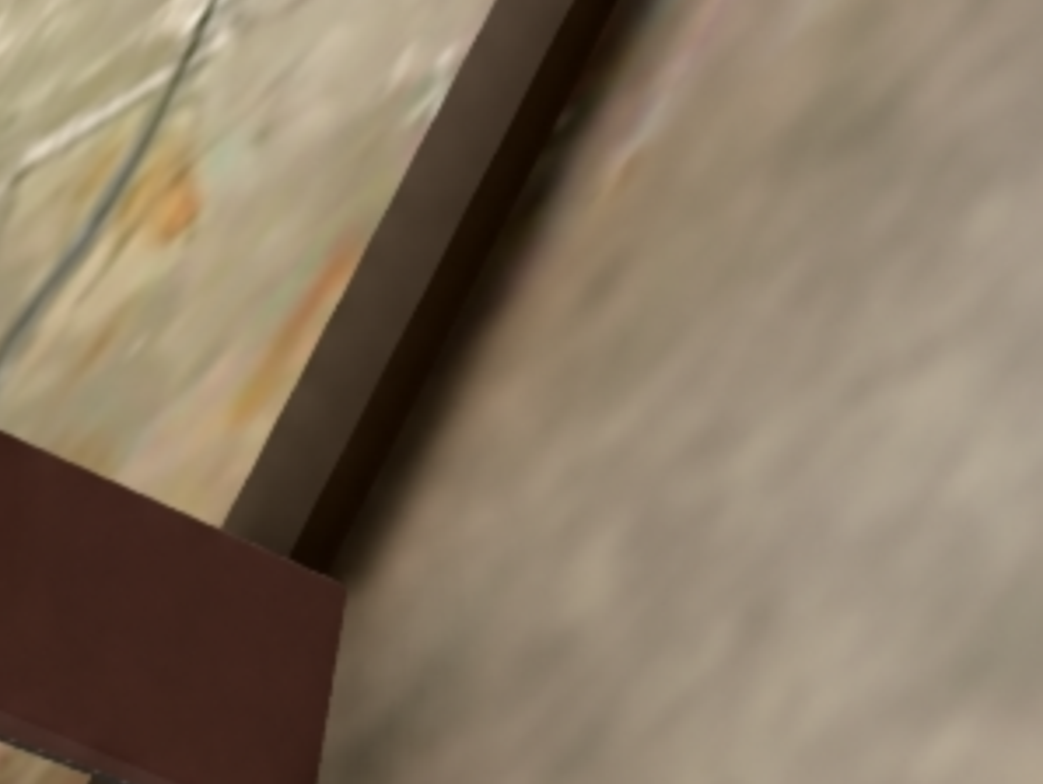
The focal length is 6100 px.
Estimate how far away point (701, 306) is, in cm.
49.1
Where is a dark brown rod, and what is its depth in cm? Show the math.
Pixel: (484, 176)
Endpoints: (378, 222), (478, 274)
Apparent size = √((478 - 378)² + (274 - 222)²) = 113 px
Real size ≈ 1.0 cm
Depth = focal length · real size / apparent size = 6100 · 1.0 / 113 = 54.0 cm
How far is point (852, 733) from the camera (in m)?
0.42
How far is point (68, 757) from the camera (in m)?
0.47
